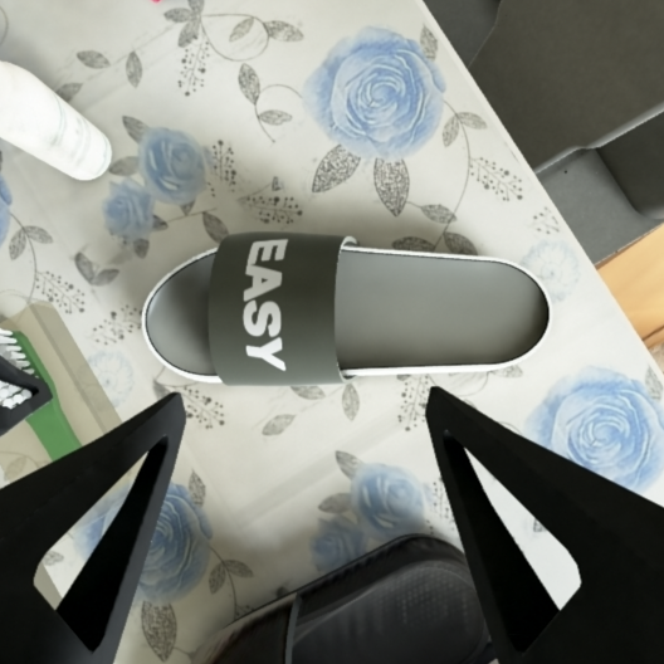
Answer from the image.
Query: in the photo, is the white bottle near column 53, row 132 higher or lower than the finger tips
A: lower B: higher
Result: B: higher
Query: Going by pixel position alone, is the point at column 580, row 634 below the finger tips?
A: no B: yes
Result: B: yes
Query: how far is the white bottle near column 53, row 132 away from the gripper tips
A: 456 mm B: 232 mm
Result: B: 232 mm
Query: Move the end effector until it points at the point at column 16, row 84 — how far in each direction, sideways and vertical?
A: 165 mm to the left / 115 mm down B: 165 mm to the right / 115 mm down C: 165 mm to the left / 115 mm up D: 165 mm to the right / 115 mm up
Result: C: 165 mm to the left / 115 mm up
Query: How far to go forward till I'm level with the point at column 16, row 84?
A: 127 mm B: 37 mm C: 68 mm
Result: A: 127 mm
